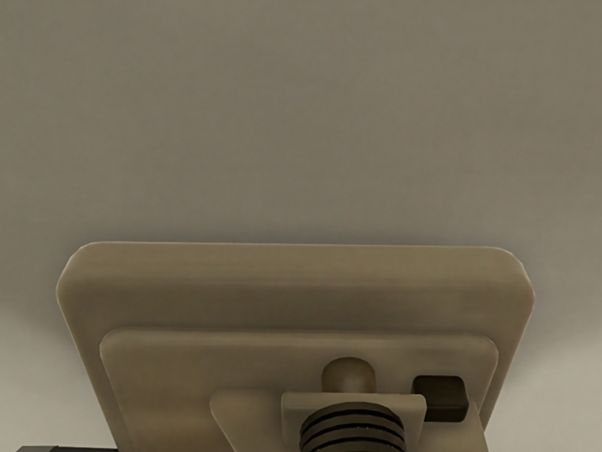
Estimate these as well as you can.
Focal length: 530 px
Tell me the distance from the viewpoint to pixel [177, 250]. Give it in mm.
Depth: 60mm.
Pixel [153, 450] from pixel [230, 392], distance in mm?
Close to 19mm.
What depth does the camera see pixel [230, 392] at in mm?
Close to 65mm.
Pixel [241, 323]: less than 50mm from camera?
No.
